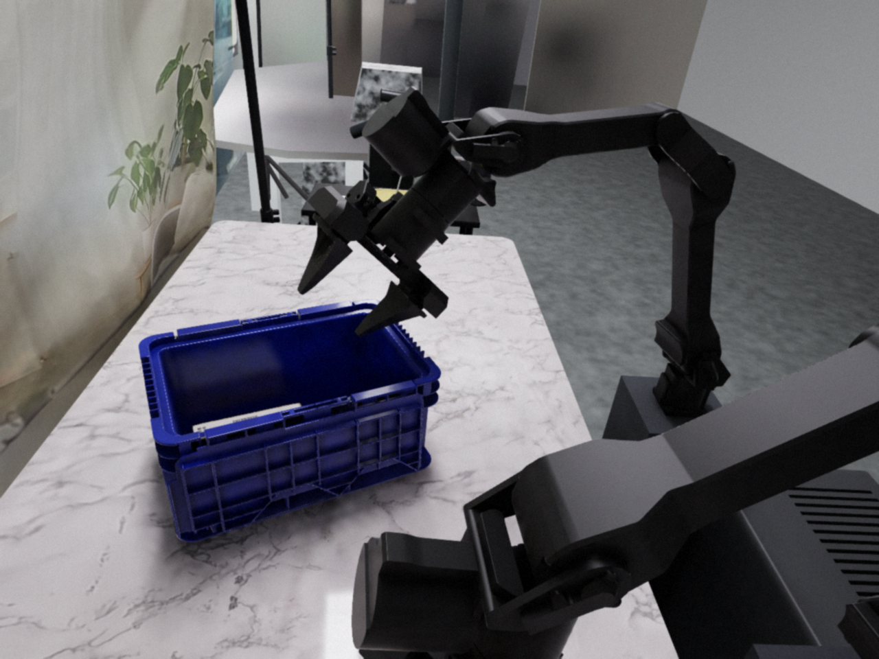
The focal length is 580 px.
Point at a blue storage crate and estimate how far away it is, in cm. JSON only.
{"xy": [313, 365], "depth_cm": 77.2}
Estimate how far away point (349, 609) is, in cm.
55.9
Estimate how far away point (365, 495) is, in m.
0.68
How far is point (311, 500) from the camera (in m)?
0.65
